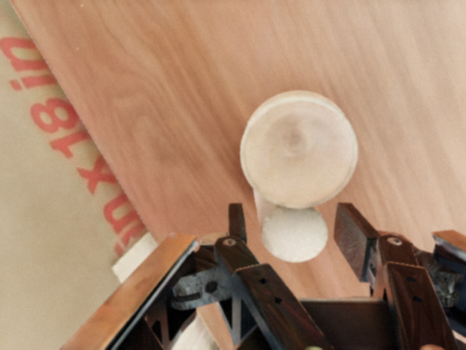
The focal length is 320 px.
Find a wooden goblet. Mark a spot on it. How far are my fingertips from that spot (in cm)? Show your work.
Where the fingertips would meet: at (287, 217), depth ≈ 17.0 cm
Wooden goblet: at (284, 138), depth ≈ 15.6 cm
Forward = object depth - fingertip depth = 15.6 - 17.0 = -1.4 cm
Right of the fingertips ≈ -0.4 cm
Down from the fingertips ≈ -4.0 cm
Distance = sqrt(forward^2 + right^2 + down^2) = sqrt((-1.4)^2 + (-0.4)^2 + (-4.0)^2) = 4.3 cm
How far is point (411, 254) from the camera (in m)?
0.11
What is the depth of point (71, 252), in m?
0.20
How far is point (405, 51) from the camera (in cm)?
17.6
